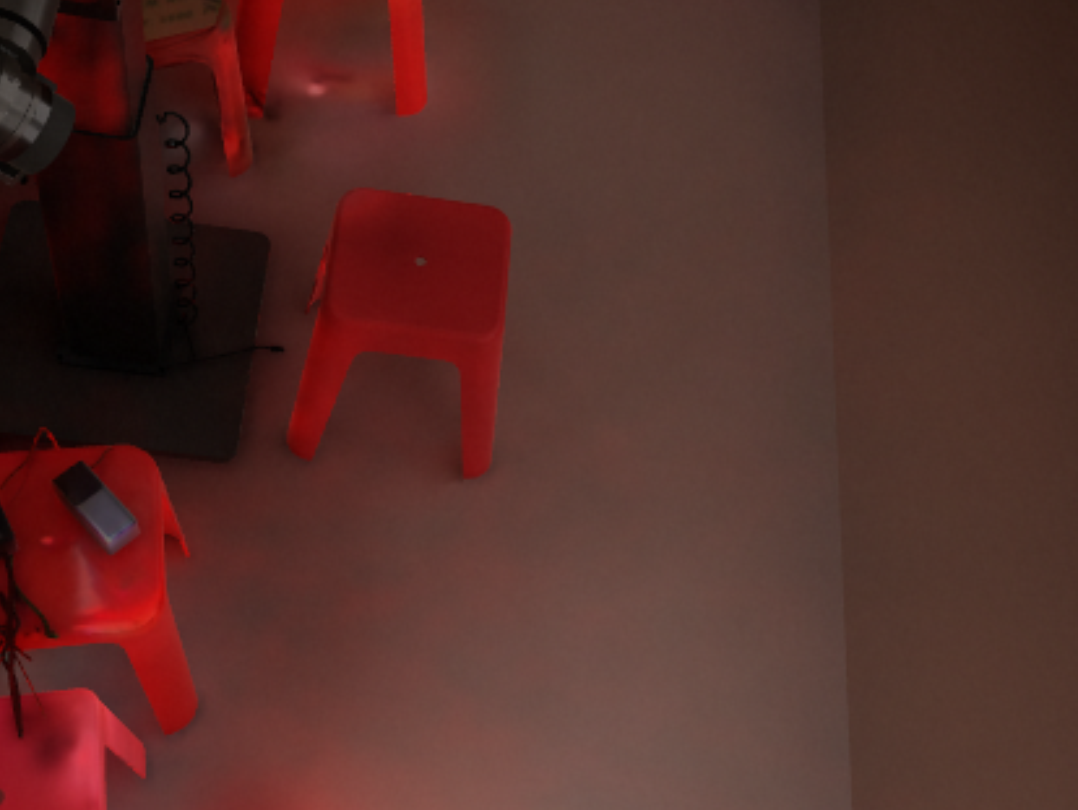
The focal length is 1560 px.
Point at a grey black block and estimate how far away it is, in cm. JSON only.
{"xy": [113, 519], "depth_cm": 222.6}
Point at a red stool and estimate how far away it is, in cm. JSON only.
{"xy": [378, 230], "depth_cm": 259.8}
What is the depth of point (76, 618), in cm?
220.2
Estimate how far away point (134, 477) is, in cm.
231.6
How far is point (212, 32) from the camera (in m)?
2.765
